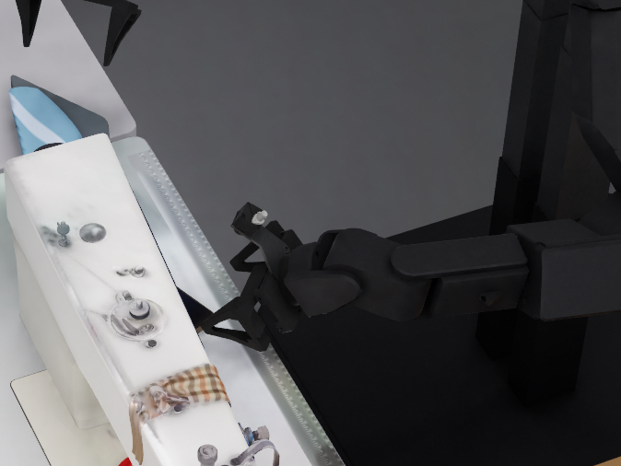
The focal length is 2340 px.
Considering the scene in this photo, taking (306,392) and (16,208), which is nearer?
(16,208)

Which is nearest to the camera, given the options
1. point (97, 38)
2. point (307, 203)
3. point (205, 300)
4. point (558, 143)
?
point (205, 300)

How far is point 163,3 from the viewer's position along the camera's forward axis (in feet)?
13.868

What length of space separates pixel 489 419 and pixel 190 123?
1.005 metres

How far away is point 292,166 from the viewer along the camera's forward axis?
3936 millimetres

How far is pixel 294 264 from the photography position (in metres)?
2.503

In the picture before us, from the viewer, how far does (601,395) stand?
3.259 m

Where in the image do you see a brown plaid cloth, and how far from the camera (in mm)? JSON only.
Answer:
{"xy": [165, 398], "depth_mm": 2262}

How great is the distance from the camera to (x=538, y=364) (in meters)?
3.181

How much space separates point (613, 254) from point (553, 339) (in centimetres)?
66.5

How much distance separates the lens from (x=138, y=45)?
13.586ft

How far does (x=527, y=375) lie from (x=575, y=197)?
33.0 centimetres

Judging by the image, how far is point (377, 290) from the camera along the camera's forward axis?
2474 mm

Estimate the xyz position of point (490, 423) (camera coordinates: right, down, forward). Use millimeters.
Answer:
(247, 261, 3215)

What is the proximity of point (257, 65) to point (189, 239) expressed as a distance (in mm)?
1401

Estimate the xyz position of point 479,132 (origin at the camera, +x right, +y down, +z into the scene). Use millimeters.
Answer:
(289, -172, 4015)

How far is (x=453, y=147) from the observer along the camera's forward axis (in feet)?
13.072

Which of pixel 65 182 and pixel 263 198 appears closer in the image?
pixel 65 182
